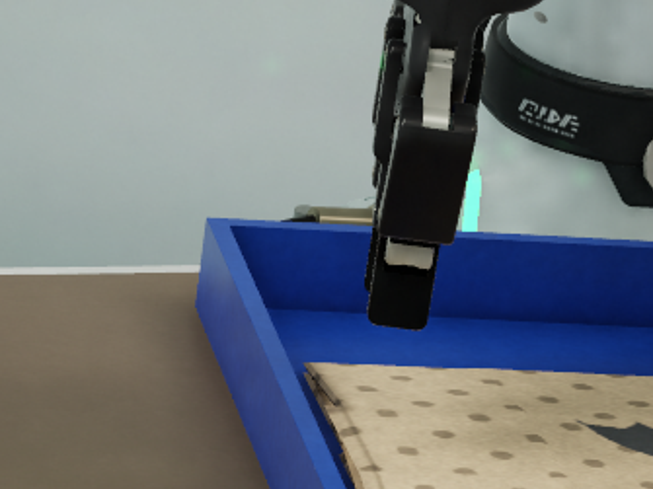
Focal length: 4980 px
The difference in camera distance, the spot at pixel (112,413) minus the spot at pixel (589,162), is -0.30 meters.
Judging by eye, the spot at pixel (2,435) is 1.86 meters from the camera.
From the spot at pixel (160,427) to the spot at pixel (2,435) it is 0.06 meters.
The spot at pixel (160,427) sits 1.88 meters from the camera.
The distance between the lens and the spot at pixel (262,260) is 1.99 meters.
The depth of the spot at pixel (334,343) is 1.97 meters.
